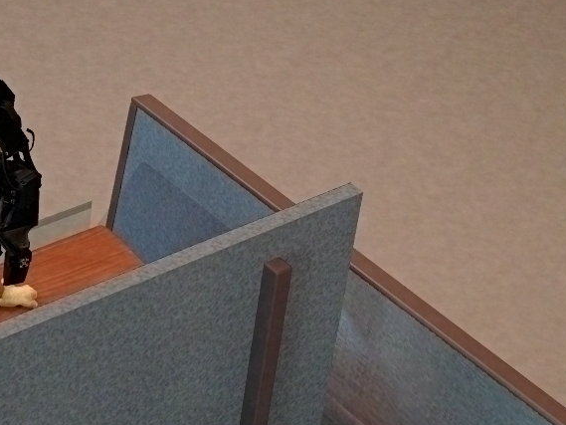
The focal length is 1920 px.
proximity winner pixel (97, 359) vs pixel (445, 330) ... pixel (97, 359)
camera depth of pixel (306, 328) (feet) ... 6.7
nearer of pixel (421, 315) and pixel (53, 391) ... pixel (53, 391)
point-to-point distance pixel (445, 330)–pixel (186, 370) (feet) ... 1.2
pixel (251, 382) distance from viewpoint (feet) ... 6.6
